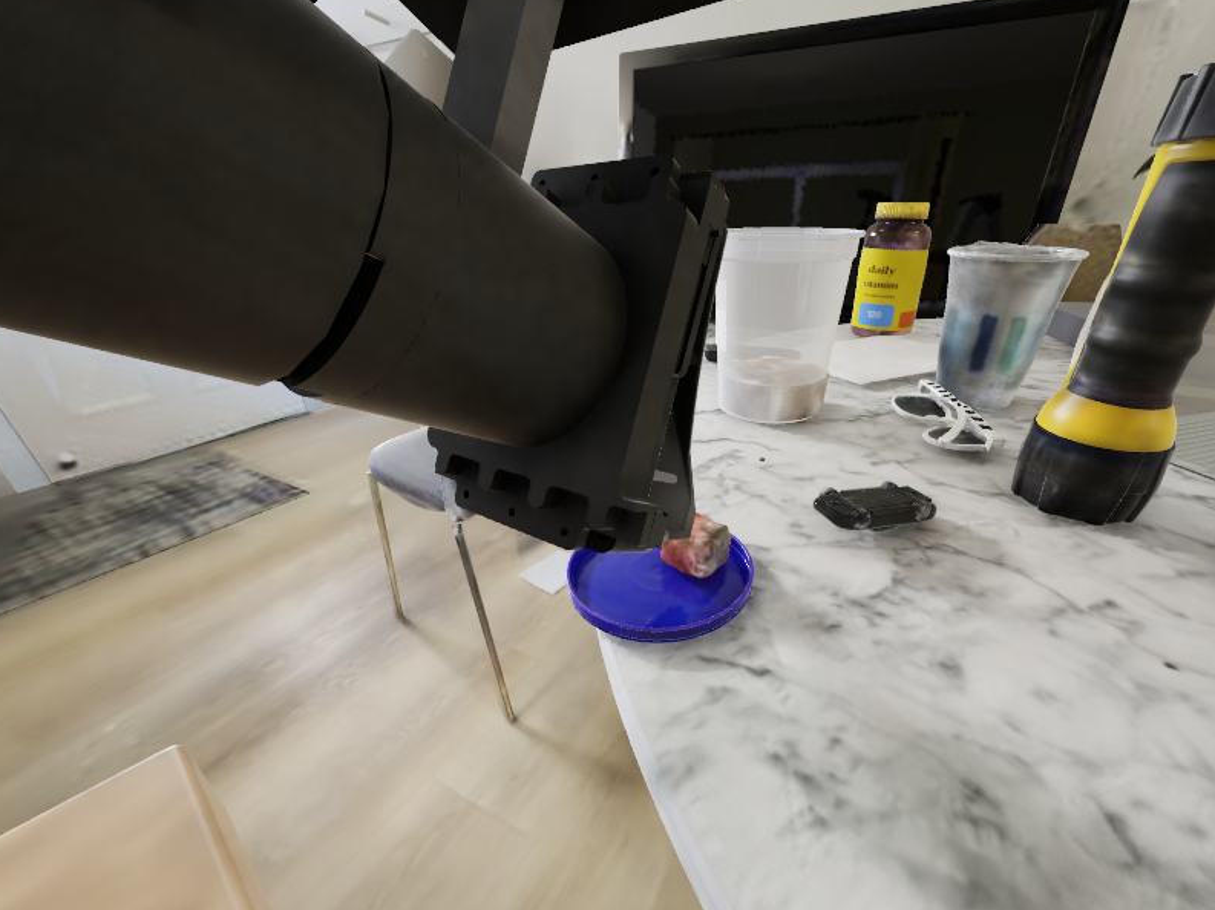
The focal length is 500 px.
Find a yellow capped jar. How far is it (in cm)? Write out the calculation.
Location: (881, 294)
Edge pixels: (858, 272), (922, 283)
Span in the image = sqrt((922 - 858)**2 + (283 - 272)**2) = 65 px
Actual span ~ 8.1 cm
Distance = focal length * actual span / span in the image = 500 * 8.1 / 65 = 62.3 cm
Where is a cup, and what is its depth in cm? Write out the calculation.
Location: (1016, 316)
Edge pixels: (1003, 407), (1018, 245)
Span in the image = sqrt((1018 - 1003)**2 + (407 - 245)**2) = 163 px
Actual span ~ 12.7 cm
Distance = focal length * actual span / span in the image = 500 * 12.7 / 163 = 39.0 cm
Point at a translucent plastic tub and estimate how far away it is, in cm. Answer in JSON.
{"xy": [788, 301], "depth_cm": 35.3}
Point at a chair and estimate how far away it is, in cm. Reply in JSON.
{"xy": [409, 478], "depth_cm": 94.1}
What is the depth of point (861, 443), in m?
0.37
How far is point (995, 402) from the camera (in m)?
0.43
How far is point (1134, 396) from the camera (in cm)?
24.8
